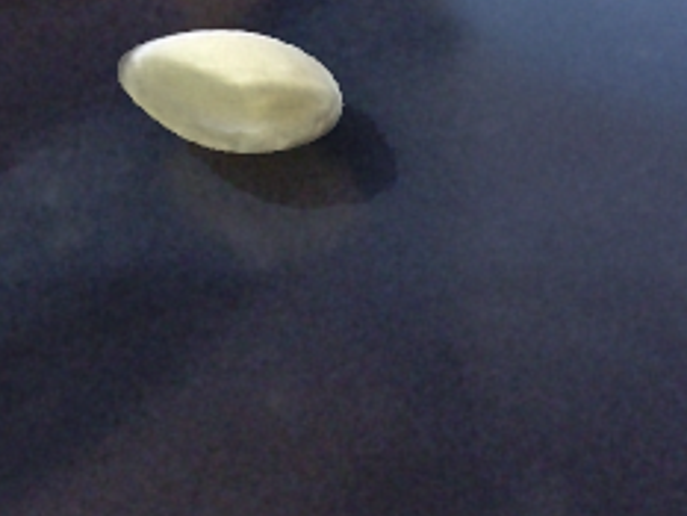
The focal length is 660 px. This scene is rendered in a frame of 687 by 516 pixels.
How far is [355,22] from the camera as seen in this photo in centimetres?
10.5

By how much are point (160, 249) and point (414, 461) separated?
0.037 meters

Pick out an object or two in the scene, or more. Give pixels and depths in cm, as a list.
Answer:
- white garlic clove (255,116): 7.0 cm

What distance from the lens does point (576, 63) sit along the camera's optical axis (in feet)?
0.288

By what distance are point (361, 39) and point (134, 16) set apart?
4.5 centimetres

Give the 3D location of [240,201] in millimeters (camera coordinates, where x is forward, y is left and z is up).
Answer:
(78, 12, 7)

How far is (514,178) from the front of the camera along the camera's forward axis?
0.242 ft

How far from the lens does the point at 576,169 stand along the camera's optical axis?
73 millimetres

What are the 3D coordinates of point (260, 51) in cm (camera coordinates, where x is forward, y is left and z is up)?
(7.8, 1.0, 2.5)

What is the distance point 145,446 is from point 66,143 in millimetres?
51

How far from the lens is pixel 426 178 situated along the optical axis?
0.250ft

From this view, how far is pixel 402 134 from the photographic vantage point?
0.083m

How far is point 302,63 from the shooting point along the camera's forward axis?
76mm

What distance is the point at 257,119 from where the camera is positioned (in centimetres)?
6.9
